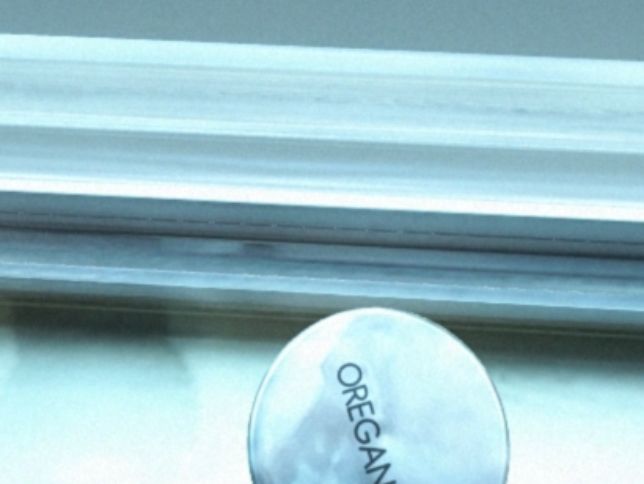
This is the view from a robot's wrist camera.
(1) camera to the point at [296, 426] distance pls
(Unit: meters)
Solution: 0.104 meters.
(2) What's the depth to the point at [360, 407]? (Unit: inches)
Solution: 4.1 inches.
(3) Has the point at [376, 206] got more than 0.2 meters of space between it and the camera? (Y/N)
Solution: N.
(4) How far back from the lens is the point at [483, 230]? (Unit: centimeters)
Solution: 16.7 centimeters.
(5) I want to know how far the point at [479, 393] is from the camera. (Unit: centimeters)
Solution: 10.5 centimeters.
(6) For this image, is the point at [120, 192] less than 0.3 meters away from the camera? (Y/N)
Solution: Y.
